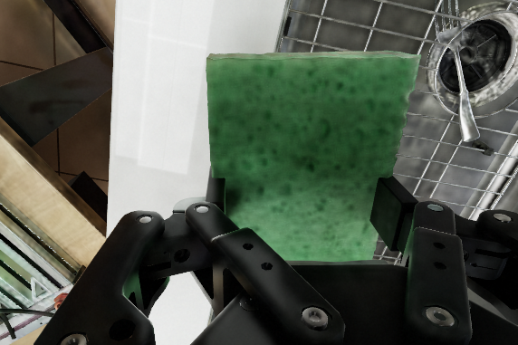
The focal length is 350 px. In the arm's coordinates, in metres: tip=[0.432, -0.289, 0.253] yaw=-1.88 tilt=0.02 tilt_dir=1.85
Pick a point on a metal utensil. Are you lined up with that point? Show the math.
Metal utensil: at (465, 114)
Where the gripper would land: (262, 86)
Offset right in the image ~ 0.254 m
Offset up in the image ~ -0.047 m
Image right, in the arm's axes = (cos(yaw), sin(yaw)) = (cos(-1.88), sin(-1.88)) = (-0.304, -0.953)
Image up, in the arm's axes = (-sin(yaw), cos(yaw)) = (0.953, -0.304)
Move = offset right * image right + offset up * image up = 0.254 * (-0.304, -0.953) + (-0.047) * (0.953, -0.304) = (-0.122, -0.228) m
Target = tip + move = (0.432, -0.289) + (-0.122, -0.228) = (0.310, -0.517) m
Distance to move = sqrt((-0.122)**2 + (-0.228)**2) = 0.259 m
Lined up (within 0.02 m)? 0.259 >= 0.02, so no
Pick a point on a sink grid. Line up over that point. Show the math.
Sink grid: at (478, 144)
Where the gripper would land: (262, 86)
Offset right in the image ~ 0.296 m
Offset up in the image ~ -0.092 m
Image right, in the arm's axes = (cos(yaw), sin(yaw)) = (cos(-1.88), sin(-1.88)) = (-0.304, -0.953)
Image up, in the arm's axes = (-sin(yaw), cos(yaw)) = (0.953, -0.304)
Move = offset right * image right + offset up * image up = 0.296 * (-0.304, -0.953) + (-0.092) * (0.953, -0.304) = (-0.178, -0.254) m
Target = tip + move = (0.432, -0.289) + (-0.178, -0.254) = (0.254, -0.543) m
Distance to move = sqrt((-0.178)**2 + (-0.254)**2) = 0.310 m
Lined up before moving (within 0.02 m)? 0.310 >= 0.02, so no
